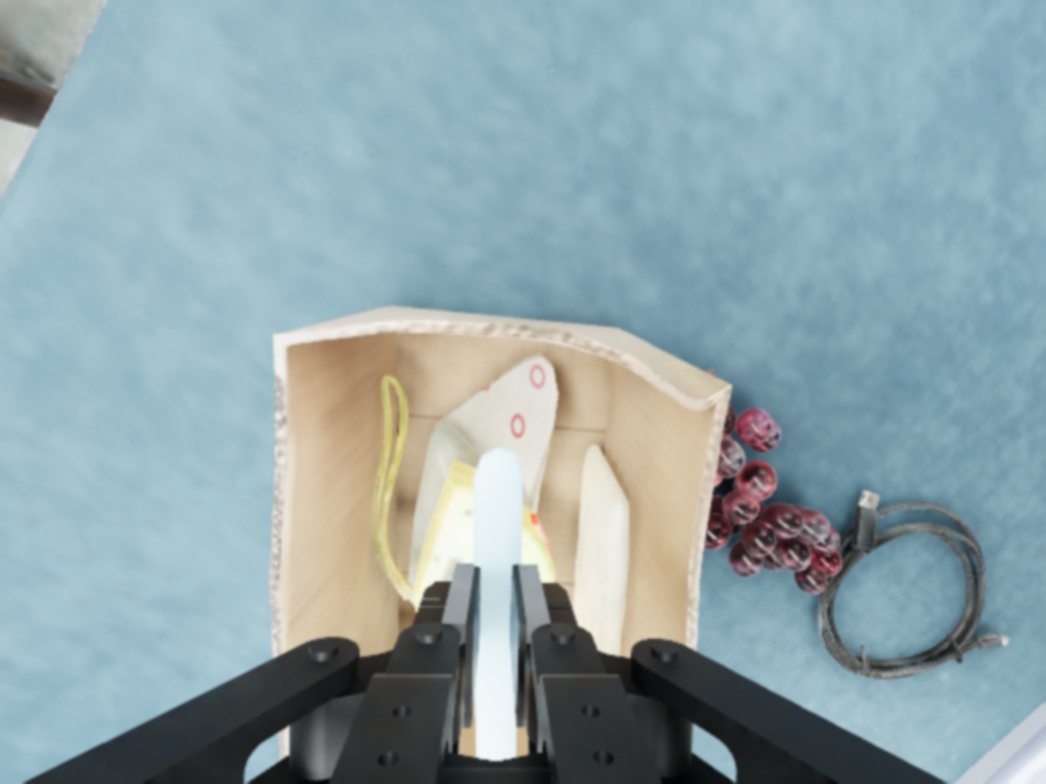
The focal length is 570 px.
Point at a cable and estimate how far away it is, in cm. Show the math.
Pixel: (968, 621)
Endpoints: (818, 607), (982, 553)
Apparent size = √((982 − 818)² + (607 − 553)²) = 173 px
Real size ≈ 10.8 cm
Depth = focal length × real size / apparent size = 570 × 10.8 / 173 = 35.6 cm
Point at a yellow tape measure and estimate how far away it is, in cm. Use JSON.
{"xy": [453, 508], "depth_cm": 26.7}
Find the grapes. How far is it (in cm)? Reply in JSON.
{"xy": [798, 539], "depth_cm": 31.9}
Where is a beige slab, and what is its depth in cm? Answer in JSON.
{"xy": [608, 610], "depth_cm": 25.9}
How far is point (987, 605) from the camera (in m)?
0.375
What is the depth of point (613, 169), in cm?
30.5
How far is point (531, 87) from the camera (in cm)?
29.5
